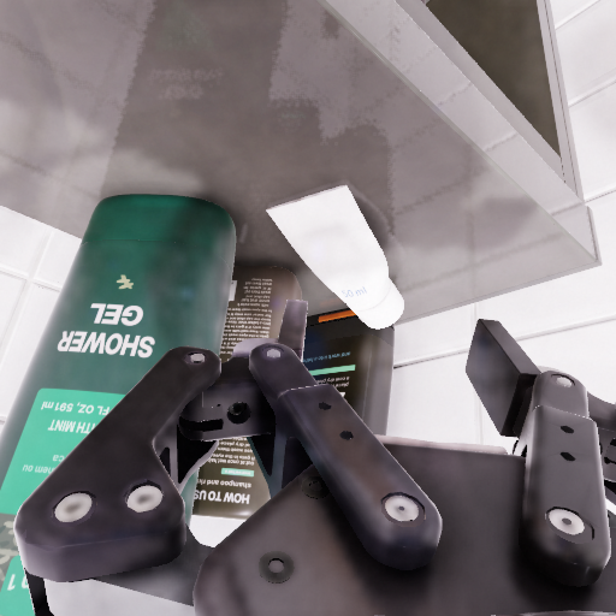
[request] I need the distance between the fingertips and the white tube at (360, 266).
[reply] The gap is 7.8cm.
[request] I need the distance between the fingertips and the spot at pixel (43, 388).
[reply] The gap is 13.8cm.
[request] I need the distance between the fingertips and the spot at pixel (606, 394).
[reply] The gap is 13.3cm.
[request] I need the distance between the fingertips and the spot at pixel (291, 173).
[reply] The gap is 8.5cm.
